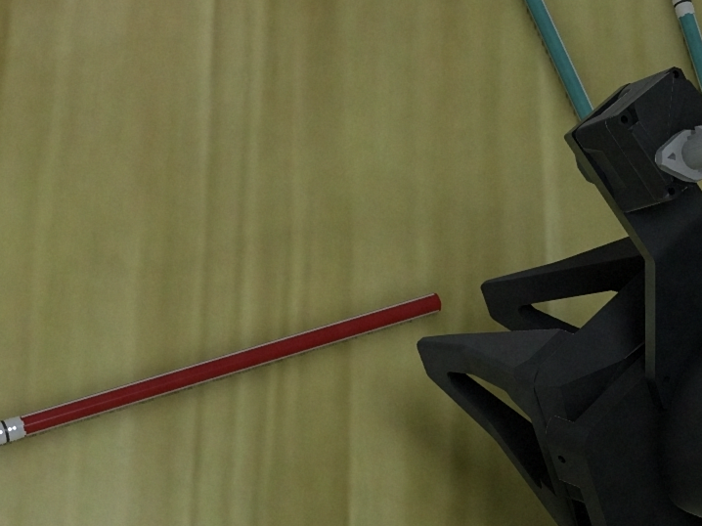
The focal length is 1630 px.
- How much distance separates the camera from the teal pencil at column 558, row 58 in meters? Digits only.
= 0.686
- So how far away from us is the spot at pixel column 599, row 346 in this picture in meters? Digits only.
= 0.446
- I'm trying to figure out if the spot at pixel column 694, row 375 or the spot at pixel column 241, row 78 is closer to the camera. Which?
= spot at pixel column 694, row 375
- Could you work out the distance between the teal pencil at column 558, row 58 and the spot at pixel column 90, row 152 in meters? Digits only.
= 0.204
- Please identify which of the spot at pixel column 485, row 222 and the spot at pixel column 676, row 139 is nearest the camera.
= spot at pixel column 676, row 139
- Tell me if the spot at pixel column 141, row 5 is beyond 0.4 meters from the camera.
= yes
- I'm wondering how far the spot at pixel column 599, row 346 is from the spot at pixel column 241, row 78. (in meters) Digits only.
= 0.247
